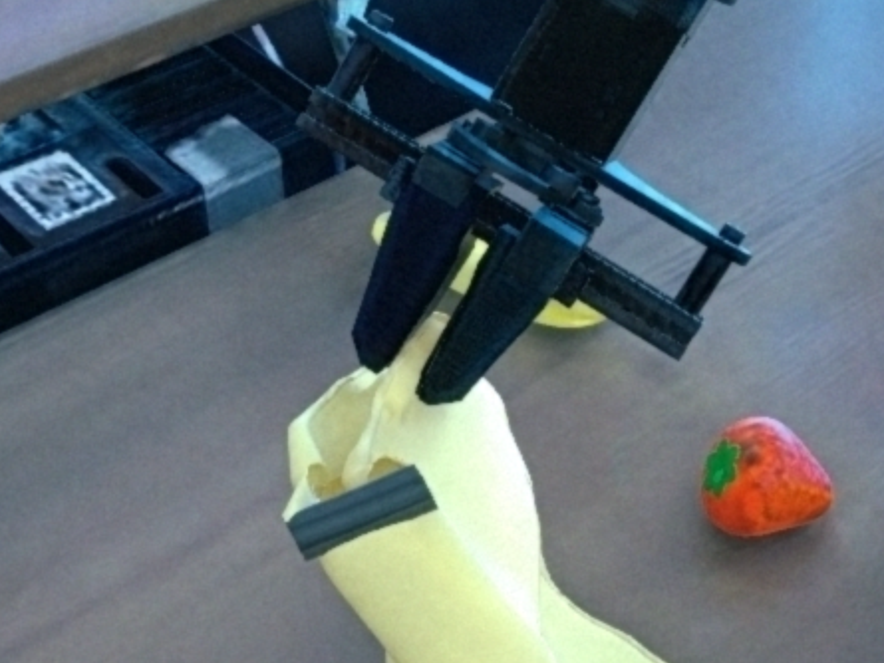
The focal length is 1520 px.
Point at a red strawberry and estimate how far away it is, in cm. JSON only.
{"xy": [745, 471], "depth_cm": 48.4}
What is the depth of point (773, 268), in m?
0.61
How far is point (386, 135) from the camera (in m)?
0.33
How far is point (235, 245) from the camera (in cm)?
62.5
